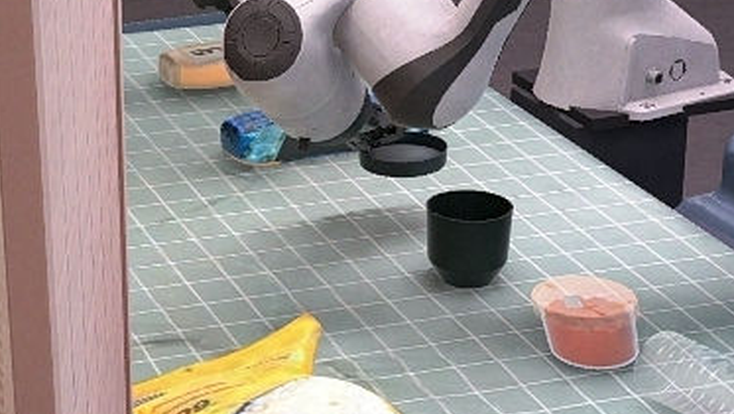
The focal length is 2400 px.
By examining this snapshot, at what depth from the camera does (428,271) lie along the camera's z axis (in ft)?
7.041

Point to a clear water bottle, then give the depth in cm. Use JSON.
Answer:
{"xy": [664, 363], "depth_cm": 186.8}

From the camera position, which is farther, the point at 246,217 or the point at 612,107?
the point at 612,107

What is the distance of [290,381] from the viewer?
181.1 cm

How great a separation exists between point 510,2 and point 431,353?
0.997 feet

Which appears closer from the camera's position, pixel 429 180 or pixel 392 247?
pixel 392 247

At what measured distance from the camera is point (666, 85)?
2.559 meters

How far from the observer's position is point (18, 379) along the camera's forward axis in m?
0.883

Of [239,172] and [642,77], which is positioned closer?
[239,172]

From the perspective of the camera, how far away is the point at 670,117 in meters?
2.547

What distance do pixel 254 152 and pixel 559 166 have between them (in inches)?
12.02

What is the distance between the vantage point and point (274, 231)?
7.299 feet

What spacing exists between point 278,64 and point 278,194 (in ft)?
1.402

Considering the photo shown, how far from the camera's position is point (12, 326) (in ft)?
2.872

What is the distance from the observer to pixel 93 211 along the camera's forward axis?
3.731 feet

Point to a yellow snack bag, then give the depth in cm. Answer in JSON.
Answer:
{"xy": [235, 411], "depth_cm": 177.9}

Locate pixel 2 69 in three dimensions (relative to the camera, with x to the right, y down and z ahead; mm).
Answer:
(-128, -48, 840)

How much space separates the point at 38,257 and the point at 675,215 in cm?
147.6

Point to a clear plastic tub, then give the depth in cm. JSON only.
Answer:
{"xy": [622, 345], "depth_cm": 195.6}

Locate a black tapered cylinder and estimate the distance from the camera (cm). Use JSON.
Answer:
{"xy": [479, 243], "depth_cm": 208.0}

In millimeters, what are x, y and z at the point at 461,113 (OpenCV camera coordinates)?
(76, -75, 1939)
